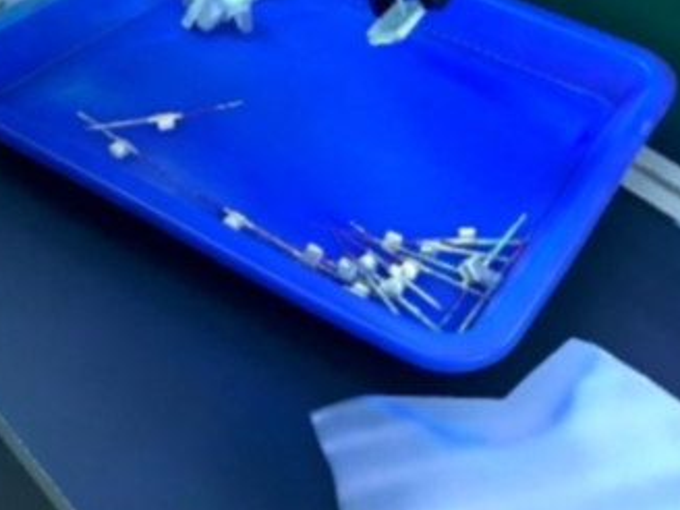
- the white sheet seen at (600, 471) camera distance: 35.2 cm
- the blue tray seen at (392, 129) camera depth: 48.8 cm
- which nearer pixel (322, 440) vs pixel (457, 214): pixel (322, 440)
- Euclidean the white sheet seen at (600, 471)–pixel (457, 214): 14.9 cm
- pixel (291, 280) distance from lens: 37.8 cm
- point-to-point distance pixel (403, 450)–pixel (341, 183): 15.4 cm
